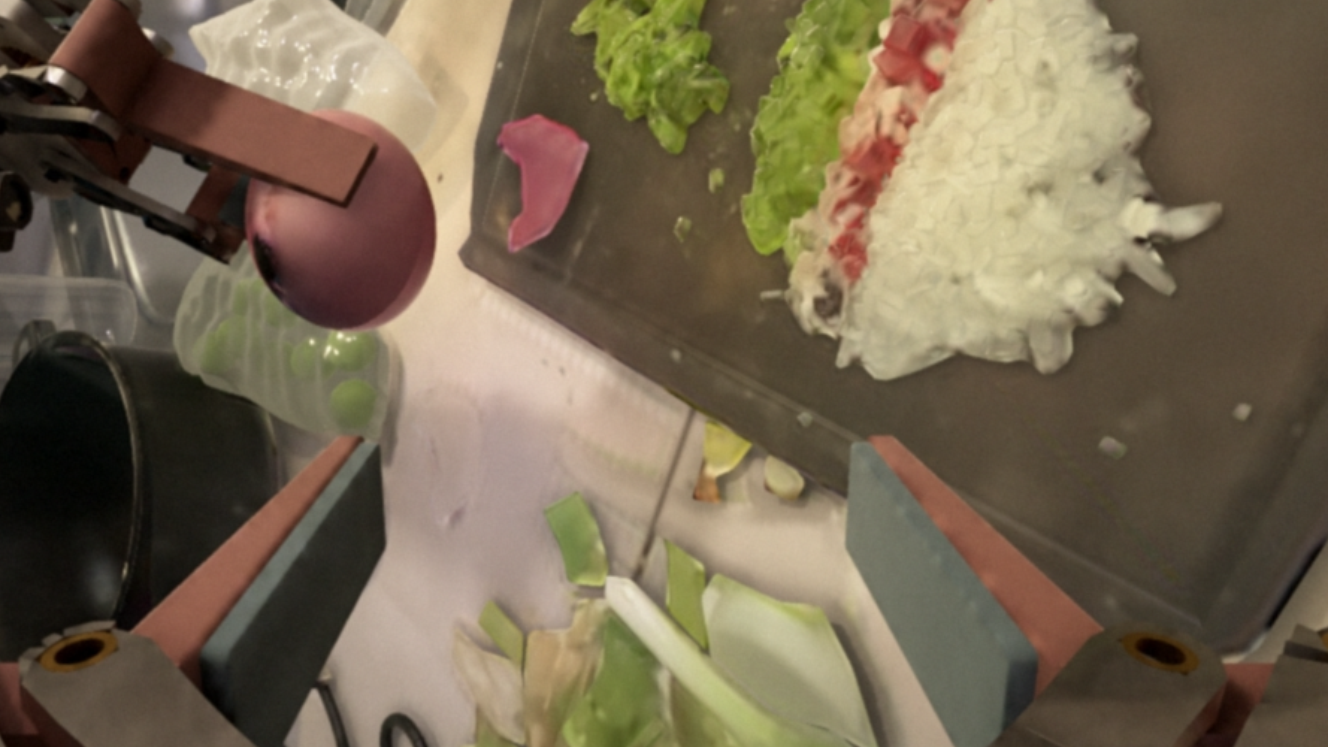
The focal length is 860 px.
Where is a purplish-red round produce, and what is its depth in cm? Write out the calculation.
Location: (384, 253)
Opposite edges: (279, 300), (410, 152)
Span in pixels = √((410 − 279)² + (300 − 152)²) = 198 px
Actual span ≈ 5.7 cm
Distance from the camera = focal length × actual span / span in pixels = 860 × 5.7 / 198 = 24.8 cm
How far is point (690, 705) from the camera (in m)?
0.309
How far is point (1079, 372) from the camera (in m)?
0.219
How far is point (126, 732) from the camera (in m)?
0.067
